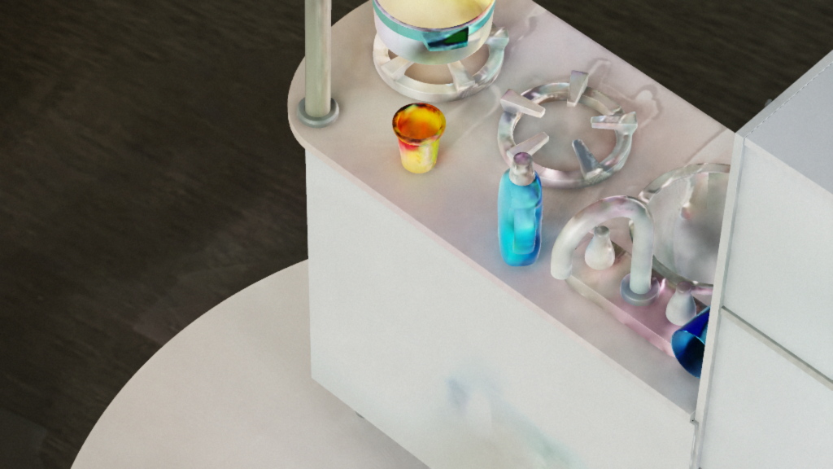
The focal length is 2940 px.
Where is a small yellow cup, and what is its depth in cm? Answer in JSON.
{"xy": [416, 142], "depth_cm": 283.7}
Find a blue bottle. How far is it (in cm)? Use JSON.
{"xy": [523, 225], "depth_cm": 274.3}
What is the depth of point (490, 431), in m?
2.987
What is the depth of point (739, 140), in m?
2.416
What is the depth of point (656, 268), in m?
2.808
